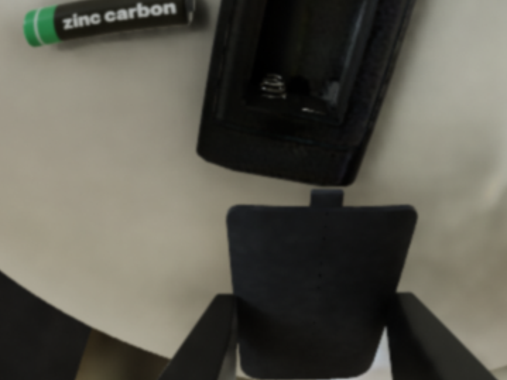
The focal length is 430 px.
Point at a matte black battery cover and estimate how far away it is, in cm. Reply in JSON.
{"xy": [302, 270], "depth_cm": 8.2}
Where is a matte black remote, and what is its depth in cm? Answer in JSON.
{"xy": [319, 12], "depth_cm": 9.0}
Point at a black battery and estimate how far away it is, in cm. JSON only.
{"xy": [102, 16], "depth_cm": 8.8}
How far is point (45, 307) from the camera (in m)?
0.345
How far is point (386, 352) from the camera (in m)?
0.155
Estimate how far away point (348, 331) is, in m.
0.095
